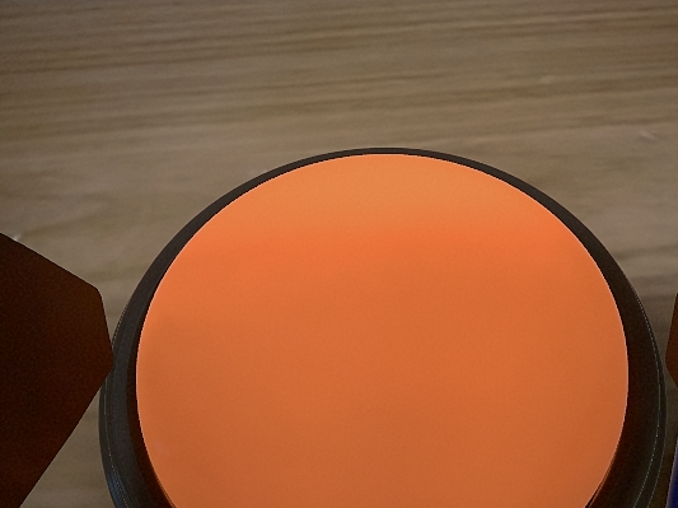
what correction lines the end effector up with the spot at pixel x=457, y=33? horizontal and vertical 0.6 inches to the right, 0.6 inches up
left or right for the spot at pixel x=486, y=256 Right
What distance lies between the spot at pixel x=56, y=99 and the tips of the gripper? 5.1 inches
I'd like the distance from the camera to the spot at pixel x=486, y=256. 4.6 inches
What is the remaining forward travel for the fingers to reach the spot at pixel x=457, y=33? 4.8 inches
